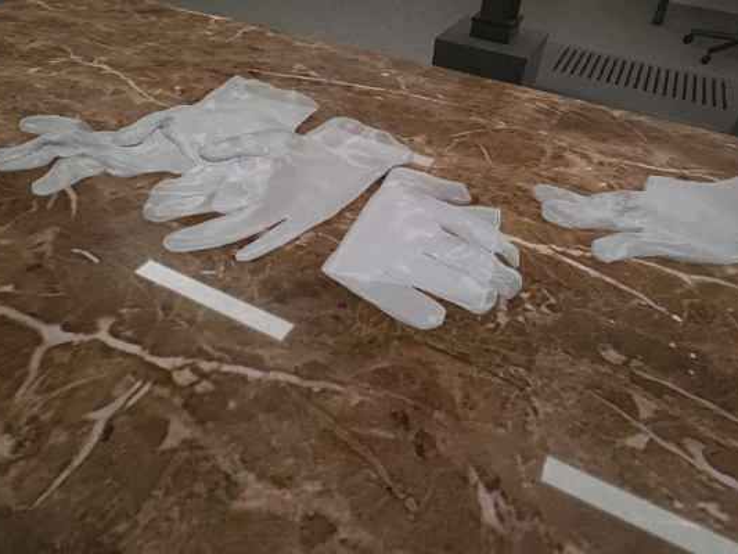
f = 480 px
**For this image, is the camera closer to the white glove near (348,158) or not, when compared with the surface at (683,334)? Return JSON.**
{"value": false}

**Would you say the surface at (612,369) or the surface at (490,456) is farther from the camera? Return JSON.**
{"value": "surface at (612,369)"}

**Depth estimate for the surface at (537,35), please. In cm, please. Return JSON.**
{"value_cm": 74.2}

**Based on this photo, what's the distance between the surface at (608,377) and the white glove near (348,158) in cm? Return JSON.**
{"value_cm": 28.1}

**Tell me if the surface at (558,133) is beyond 30 cm from the camera. Return JSON.**
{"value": true}

